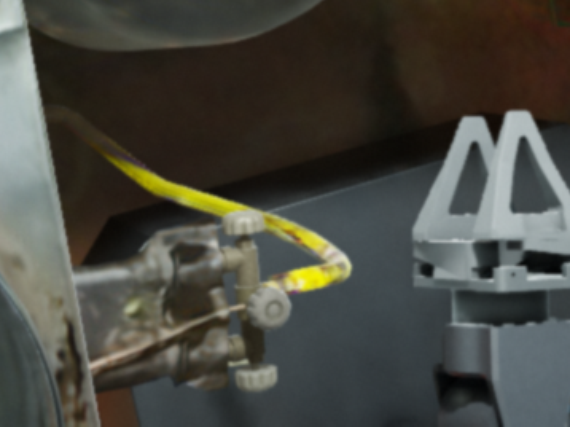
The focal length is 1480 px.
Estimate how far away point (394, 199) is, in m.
1.588
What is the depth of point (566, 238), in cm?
84.2
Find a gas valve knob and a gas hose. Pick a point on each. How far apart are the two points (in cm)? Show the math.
Gas valve knob: at (265, 372), depth ≈ 101.8 cm
Gas hose: at (331, 255), depth ≈ 110.5 cm
Offset in the image plane ≈ 8.2 cm
Depth offset = 110.5 - 101.8 = 8.7 cm
Distance = √(offset in the image plane² + depth offset²) = √(8.2² + 8.7²) = 12.0 cm
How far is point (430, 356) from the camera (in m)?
1.617
